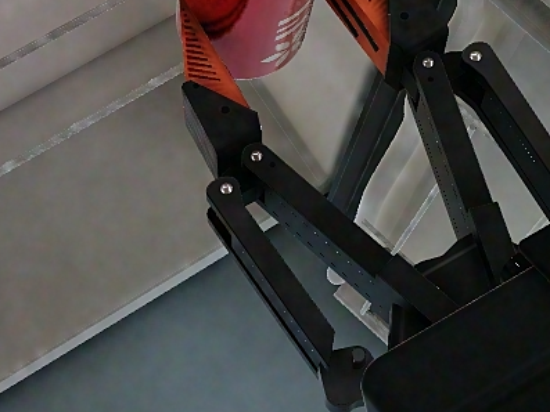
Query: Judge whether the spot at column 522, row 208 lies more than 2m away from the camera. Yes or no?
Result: no
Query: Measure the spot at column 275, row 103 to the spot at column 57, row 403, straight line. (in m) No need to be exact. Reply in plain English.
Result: From the spot at column 275, row 103 to the spot at column 57, row 403 it is 0.3m.
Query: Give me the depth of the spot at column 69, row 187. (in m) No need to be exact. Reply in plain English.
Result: Seen from the camera, the spot at column 69, row 187 lies at a depth of 1.3m.
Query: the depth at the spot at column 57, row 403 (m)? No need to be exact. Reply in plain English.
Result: The photo places the spot at column 57, row 403 at a depth of 1.3m.
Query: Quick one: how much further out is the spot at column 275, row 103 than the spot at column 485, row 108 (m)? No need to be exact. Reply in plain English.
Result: The offset in depth of the spot at column 275, row 103 relative to the spot at column 485, row 108 is 0.7m.
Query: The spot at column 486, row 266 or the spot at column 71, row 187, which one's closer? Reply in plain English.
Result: Looking at the spot at column 71, row 187 and the spot at column 486, row 266, what sits nearer the lens is the spot at column 486, row 266.
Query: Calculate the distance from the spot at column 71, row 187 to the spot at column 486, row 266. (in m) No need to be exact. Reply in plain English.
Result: A straight line from the spot at column 71, row 187 to the spot at column 486, row 266 would be 0.7m long.
